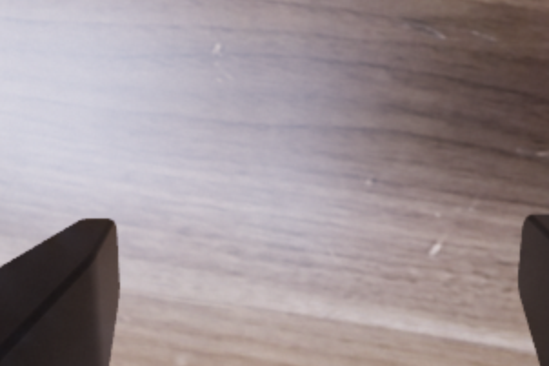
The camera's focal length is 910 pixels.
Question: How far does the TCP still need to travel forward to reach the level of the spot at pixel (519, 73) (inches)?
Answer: 6.7 in

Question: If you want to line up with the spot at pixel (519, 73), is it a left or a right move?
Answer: right

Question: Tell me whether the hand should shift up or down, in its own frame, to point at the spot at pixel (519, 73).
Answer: down

